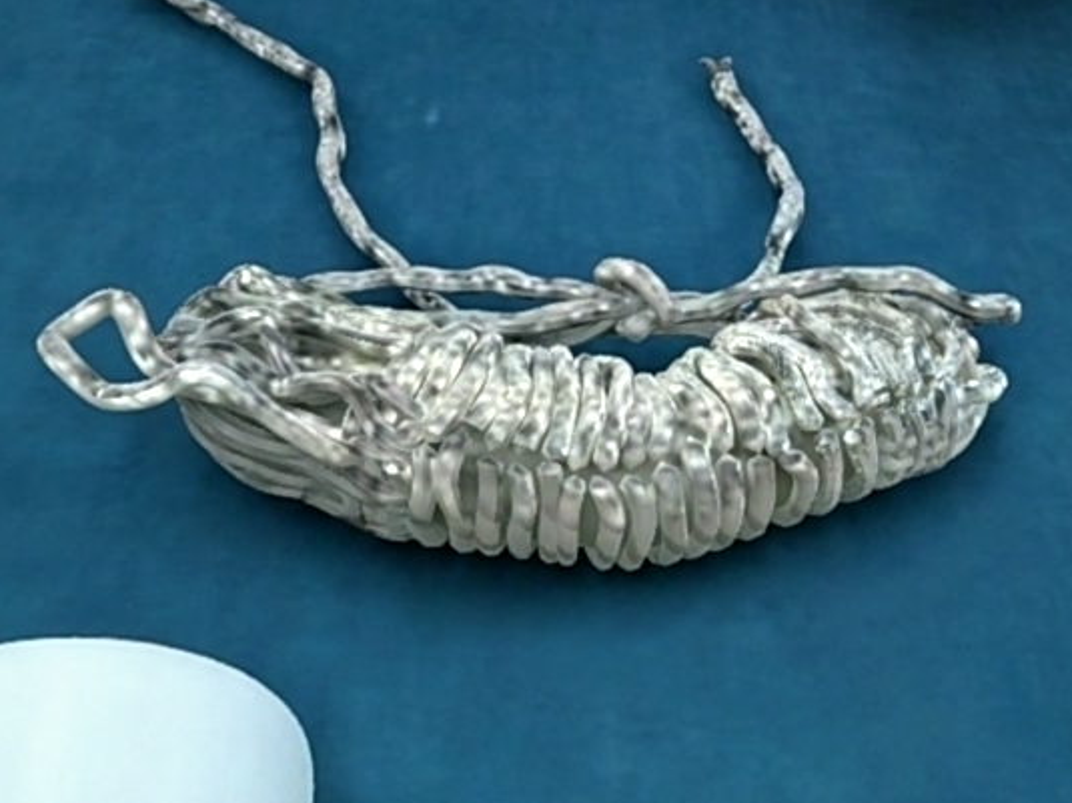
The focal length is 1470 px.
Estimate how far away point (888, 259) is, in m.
0.345
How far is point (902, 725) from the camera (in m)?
0.272
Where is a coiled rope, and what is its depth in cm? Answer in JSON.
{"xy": [343, 427], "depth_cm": 25.6}
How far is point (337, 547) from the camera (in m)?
0.282
